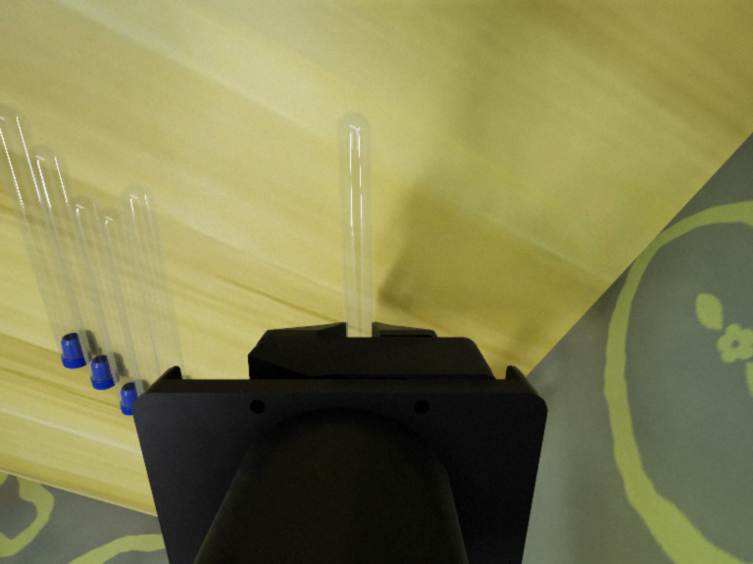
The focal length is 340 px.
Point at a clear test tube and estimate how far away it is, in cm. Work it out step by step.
Pixel: (355, 264)
Edge pixels: (340, 223), (374, 223)
Size in pixels = 374 - 340 = 34 px
True size ≈ 1.5 cm
Depth = focal length * true size / size in pixels = 340 * 1.5 / 34 = 15.0 cm
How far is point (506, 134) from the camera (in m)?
0.172
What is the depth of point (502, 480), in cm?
9.0
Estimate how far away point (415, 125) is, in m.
0.172
